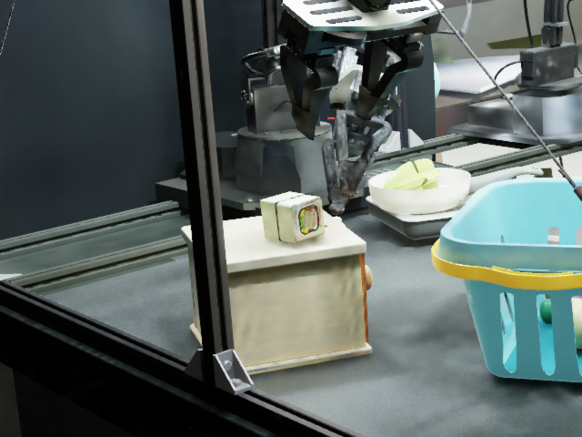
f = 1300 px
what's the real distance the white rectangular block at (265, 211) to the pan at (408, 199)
0.36 metres
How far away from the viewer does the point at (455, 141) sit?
2.07 metres
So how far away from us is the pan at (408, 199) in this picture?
1.51 metres
